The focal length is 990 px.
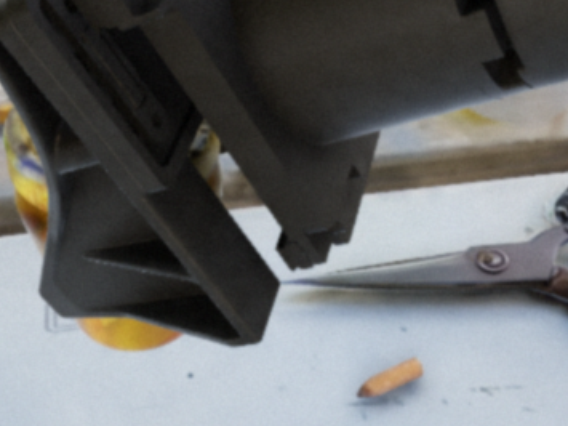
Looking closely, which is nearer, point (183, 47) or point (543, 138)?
point (183, 47)

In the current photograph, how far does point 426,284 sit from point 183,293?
181 mm

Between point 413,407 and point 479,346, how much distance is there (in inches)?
1.65

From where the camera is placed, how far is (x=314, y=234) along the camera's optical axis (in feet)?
0.79

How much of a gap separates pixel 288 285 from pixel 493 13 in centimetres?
25.3

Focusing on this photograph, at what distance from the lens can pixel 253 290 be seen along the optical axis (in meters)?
0.24

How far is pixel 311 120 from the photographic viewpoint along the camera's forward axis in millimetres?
224

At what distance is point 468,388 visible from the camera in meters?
0.40

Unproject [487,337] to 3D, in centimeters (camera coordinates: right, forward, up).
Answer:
(8.6, 41.4, -5.3)

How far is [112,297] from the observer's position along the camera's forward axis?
0.28 m

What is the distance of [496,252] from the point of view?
43.1 centimetres

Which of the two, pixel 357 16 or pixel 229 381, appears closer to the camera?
pixel 357 16

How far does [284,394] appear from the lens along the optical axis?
0.40m

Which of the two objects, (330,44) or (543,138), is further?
(543,138)

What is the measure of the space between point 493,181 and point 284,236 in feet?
0.84

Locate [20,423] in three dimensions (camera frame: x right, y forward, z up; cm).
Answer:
(-10.4, 39.2, -8.3)

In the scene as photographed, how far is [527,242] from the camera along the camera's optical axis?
435 millimetres
